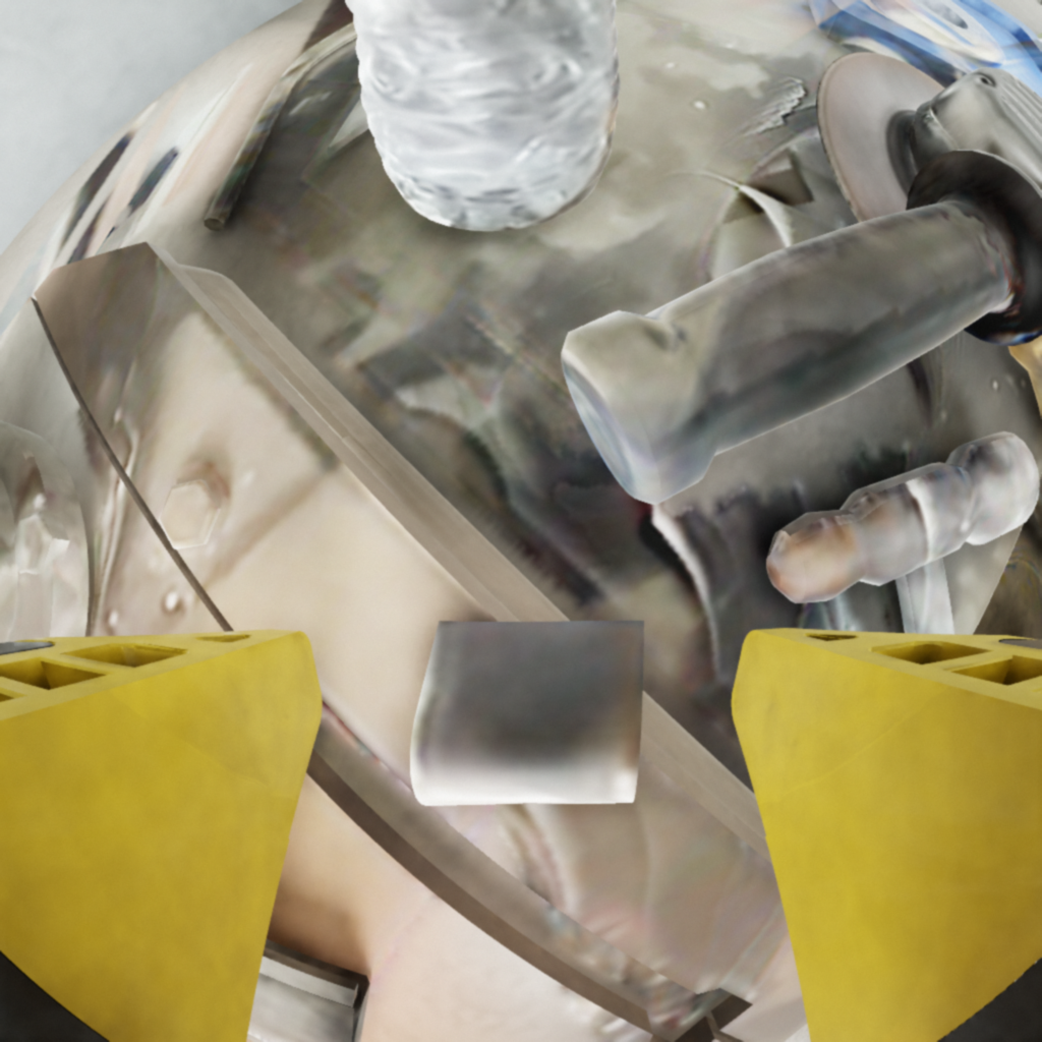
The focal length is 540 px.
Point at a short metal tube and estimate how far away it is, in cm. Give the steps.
Pixel: (478, 681)
Endpoints: (416, 713), (642, 713)
Size in pixels = 642 - 416 = 226 px
Real size ≈ 3.1 cm
Depth = focal length · real size / size in pixels = 540 · 3.1 / 226 = 7.4 cm
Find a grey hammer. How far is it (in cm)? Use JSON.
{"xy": [912, 526], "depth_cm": 10.3}
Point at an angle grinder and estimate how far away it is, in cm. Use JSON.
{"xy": [821, 331], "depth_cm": 7.0}
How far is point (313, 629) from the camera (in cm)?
8.9
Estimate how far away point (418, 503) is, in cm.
11.3
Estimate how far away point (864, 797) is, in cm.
4.0
